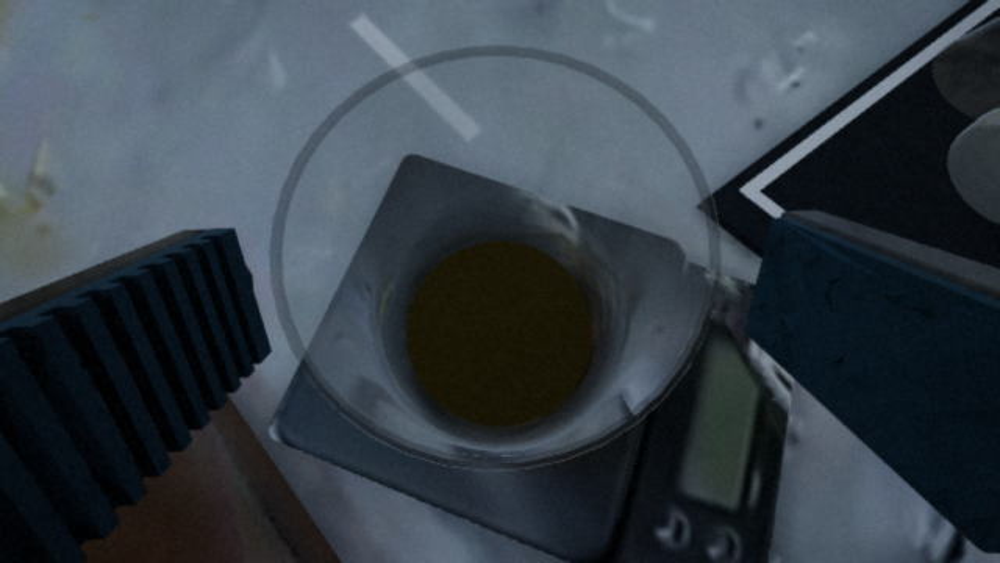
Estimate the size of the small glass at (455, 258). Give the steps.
True span: about 6.5 cm
Edges: (270, 258), (721, 258)
Span in the image = 721 - 270 = 451 px
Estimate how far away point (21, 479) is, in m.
0.036
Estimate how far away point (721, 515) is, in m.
0.154
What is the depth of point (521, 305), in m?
0.147
